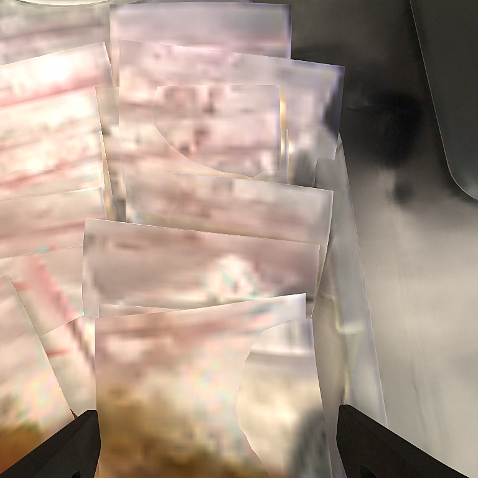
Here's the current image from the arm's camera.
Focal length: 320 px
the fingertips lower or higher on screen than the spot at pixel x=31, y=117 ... lower
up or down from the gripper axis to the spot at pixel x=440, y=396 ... down
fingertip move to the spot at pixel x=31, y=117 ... 74 mm to the left, 95 mm up, 56 mm forward
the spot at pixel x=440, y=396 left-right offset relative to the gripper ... 119 mm to the right
